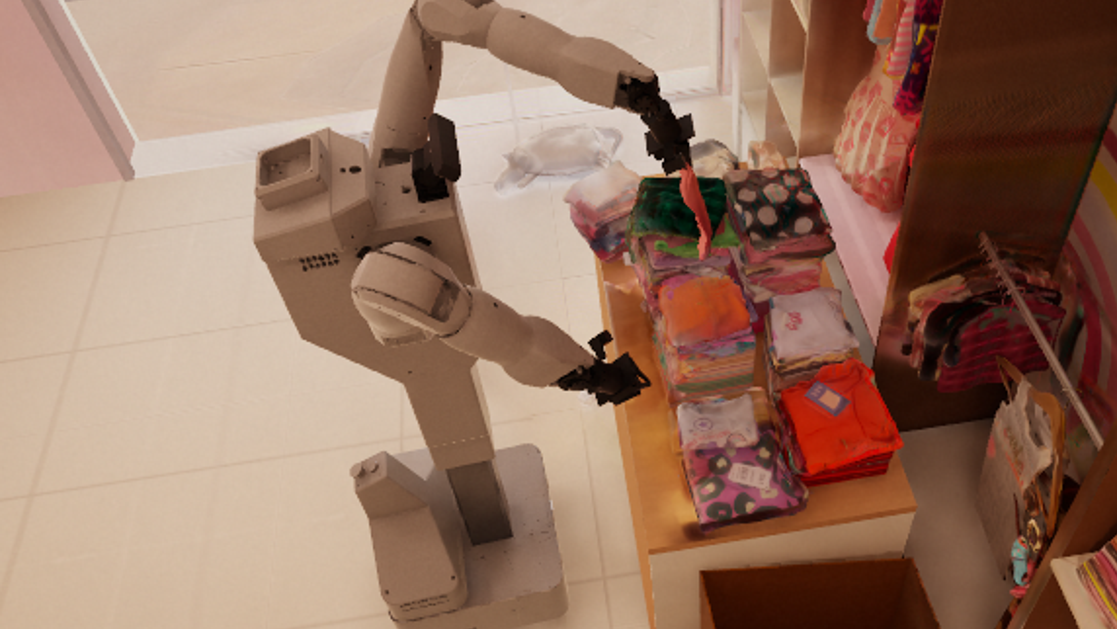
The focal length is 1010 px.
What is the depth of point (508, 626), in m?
2.945
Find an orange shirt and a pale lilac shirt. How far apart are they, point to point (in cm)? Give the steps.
Orange shirt: at (723, 307), depth ~ 220.3 cm
Pale lilac shirt: at (803, 336), depth ~ 223.3 cm
Difference across the image ~ 19.2 cm
Depth difference = 223.3 - 220.3 = 3.0 cm
Straight-line distance = sqrt(difference across the image**2 + depth difference**2) = sqrt(19.2**2 + 3.0**2) = 19.4 cm
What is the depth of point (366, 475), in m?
2.672
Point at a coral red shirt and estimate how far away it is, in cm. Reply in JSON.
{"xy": [692, 196], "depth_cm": 204.8}
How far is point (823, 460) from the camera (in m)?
2.098
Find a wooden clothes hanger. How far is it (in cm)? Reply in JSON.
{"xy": [1035, 422], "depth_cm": 225.6}
